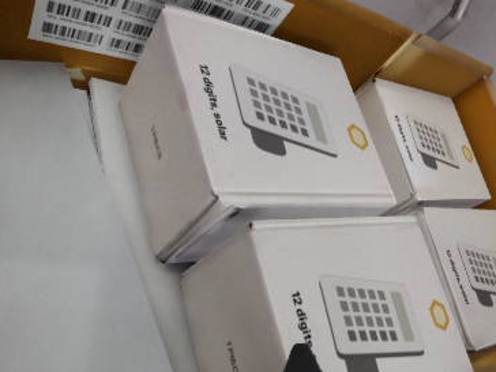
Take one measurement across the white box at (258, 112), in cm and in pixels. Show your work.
Physical span ≈ 17.0 cm
Edge pixels: (128, 145), (351, 89)
Span in the image = sqrt((351 - 128)^2 + (145 - 89)^2) = 230 px
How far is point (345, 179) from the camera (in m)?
0.28
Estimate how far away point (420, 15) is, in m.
0.76
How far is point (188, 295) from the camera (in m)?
0.27
